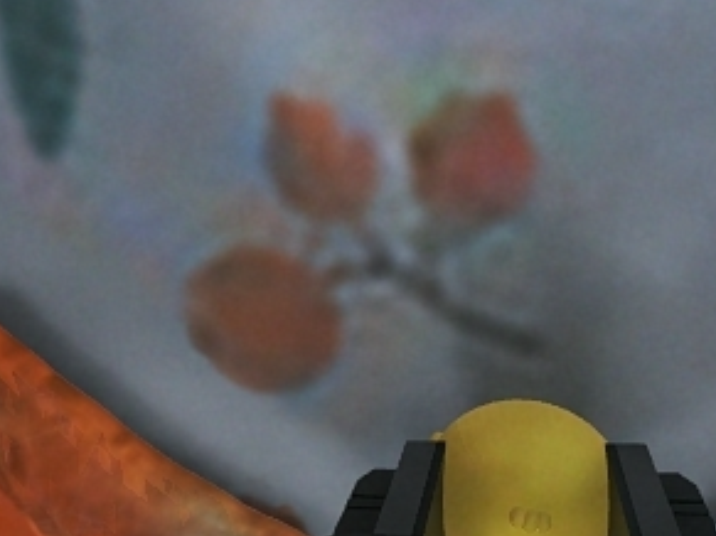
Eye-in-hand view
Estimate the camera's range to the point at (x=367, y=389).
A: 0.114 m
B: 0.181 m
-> B
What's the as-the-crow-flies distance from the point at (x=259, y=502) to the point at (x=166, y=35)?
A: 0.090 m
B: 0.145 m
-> A
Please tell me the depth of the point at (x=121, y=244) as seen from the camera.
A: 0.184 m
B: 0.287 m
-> A
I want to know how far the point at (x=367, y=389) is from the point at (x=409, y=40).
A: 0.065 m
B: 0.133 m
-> A
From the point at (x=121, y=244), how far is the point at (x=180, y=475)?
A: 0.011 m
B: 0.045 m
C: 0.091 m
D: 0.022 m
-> B
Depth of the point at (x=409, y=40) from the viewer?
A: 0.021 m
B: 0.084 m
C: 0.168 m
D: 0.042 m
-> C
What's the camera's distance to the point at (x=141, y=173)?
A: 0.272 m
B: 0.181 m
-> B
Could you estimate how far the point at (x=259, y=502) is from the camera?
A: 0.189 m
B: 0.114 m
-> A
